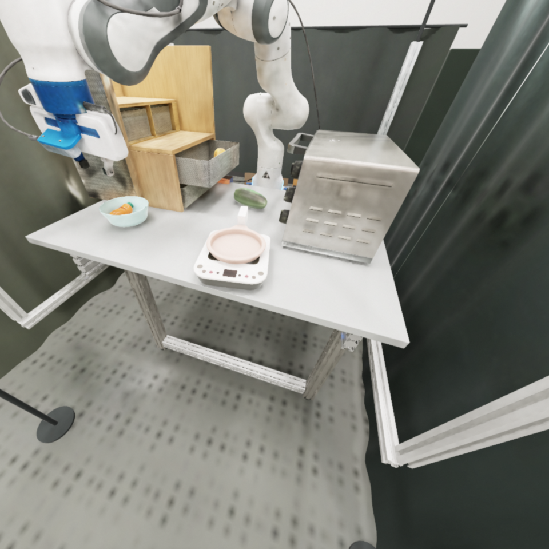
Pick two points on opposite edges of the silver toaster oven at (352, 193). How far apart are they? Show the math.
Real span ≈ 20.4 cm
Endpoints: (297, 182), (401, 204)
Span in pixels = sqrt((401 - 297)^2 + (204 - 182)^2) = 106 px
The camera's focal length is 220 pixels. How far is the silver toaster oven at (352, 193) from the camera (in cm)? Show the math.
Depth = focal length * real span / span in pixels = 220 * 20.4 / 106 = 42.3 cm
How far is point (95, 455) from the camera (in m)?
0.902
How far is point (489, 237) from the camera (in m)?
0.561
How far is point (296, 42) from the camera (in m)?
1.207
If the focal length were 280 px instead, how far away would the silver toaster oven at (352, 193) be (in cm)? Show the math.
Depth = focal length * real span / span in pixels = 280 * 20.4 / 106 = 53.9 cm
